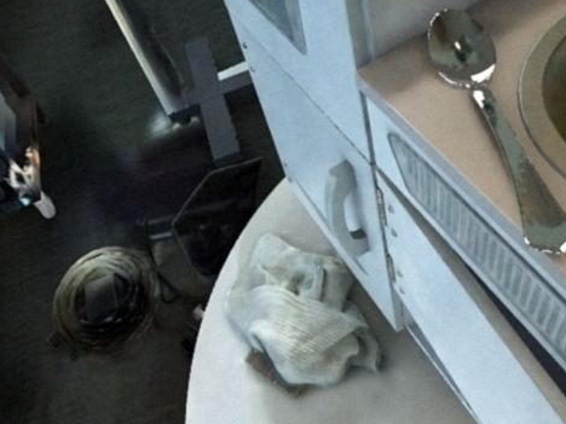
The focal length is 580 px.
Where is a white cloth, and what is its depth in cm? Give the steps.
Pixel: (266, 308)
Endpoints: (240, 336), (349, 293)
Apparent size = √((349 - 240)² + (336 - 293)²) = 117 px
True size ≈ 15.0 cm
Depth = focal length · true size / apparent size = 580 · 15.0 / 117 = 74.4 cm
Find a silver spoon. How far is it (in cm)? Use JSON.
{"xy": [466, 65], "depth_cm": 30.4}
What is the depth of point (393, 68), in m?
0.320
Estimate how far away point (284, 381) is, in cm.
67.2
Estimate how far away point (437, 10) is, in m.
0.322
